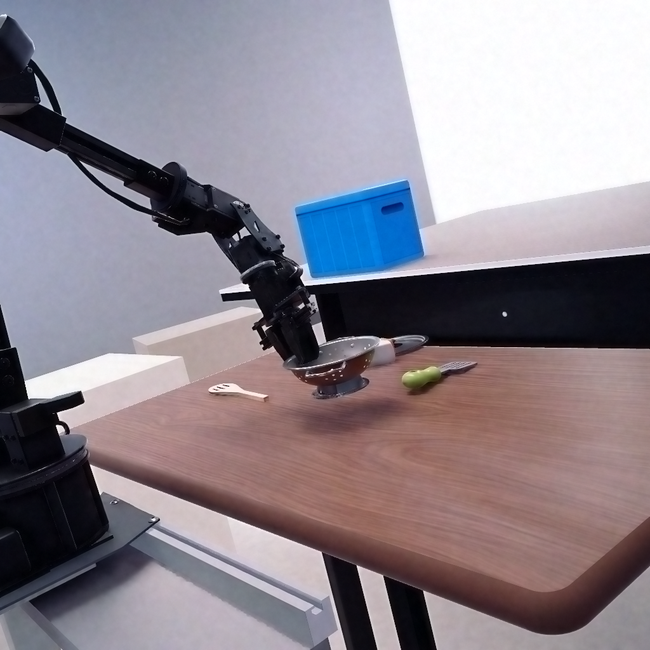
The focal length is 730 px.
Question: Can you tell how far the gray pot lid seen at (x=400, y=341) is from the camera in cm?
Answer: 97.9 centimetres

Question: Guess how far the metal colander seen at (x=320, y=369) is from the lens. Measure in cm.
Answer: 67.2 centimetres

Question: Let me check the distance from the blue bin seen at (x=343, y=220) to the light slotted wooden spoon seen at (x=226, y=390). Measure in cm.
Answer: 28.8 centimetres

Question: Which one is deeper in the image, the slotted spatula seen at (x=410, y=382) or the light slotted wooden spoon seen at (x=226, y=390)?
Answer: the light slotted wooden spoon

